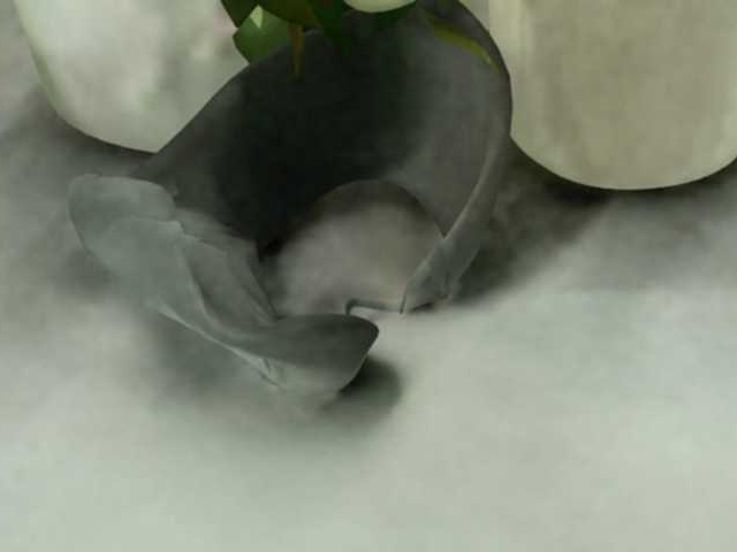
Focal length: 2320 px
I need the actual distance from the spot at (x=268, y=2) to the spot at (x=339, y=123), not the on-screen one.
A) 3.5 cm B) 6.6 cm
B
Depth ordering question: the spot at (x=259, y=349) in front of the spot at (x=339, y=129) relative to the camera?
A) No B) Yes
B
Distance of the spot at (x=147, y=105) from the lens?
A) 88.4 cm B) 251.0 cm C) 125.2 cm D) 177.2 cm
A
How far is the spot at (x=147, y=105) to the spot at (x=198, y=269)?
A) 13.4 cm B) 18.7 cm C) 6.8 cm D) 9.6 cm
B
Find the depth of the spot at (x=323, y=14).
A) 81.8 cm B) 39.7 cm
A
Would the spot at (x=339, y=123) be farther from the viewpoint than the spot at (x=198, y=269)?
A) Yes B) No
A
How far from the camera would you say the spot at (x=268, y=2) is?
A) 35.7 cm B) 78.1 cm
B
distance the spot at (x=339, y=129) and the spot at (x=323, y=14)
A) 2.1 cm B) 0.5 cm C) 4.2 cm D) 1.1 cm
C
